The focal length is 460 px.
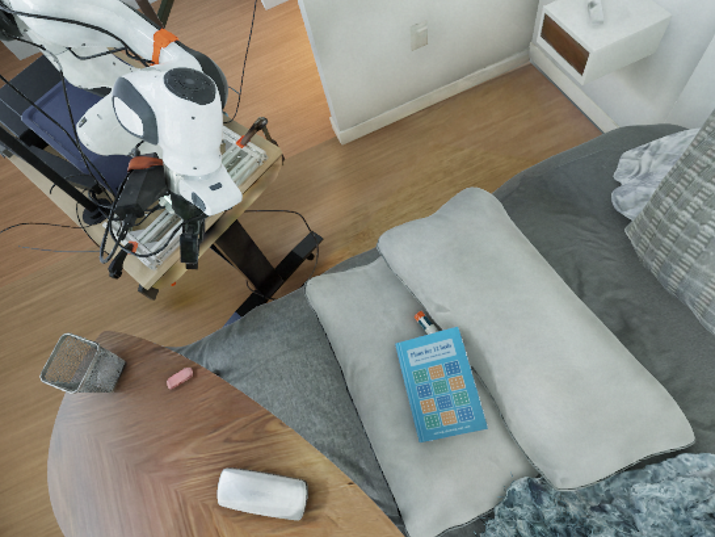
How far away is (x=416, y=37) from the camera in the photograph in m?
2.075

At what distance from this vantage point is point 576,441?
3.366ft

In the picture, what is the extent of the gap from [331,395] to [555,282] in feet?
2.271

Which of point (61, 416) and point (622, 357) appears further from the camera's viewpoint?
point (622, 357)

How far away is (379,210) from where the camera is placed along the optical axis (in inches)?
87.17

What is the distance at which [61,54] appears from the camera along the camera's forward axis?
3.018 ft

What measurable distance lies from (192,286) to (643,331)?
1.840 meters

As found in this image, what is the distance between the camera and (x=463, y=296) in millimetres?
1121

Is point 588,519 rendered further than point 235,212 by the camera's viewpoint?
No

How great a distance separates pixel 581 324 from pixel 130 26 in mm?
1105

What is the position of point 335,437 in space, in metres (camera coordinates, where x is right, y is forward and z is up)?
(-0.064, 1.301, -0.480)

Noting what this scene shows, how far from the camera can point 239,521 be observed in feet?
2.610

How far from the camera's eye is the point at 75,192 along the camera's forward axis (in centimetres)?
137.7

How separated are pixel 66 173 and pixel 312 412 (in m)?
1.154

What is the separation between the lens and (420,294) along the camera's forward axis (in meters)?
1.174

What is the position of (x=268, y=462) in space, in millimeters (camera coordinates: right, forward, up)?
(-161, 825, -350)

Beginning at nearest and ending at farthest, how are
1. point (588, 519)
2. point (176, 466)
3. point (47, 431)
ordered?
point (176, 466)
point (588, 519)
point (47, 431)

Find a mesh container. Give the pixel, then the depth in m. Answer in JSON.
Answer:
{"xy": [113, 372], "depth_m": 0.915}
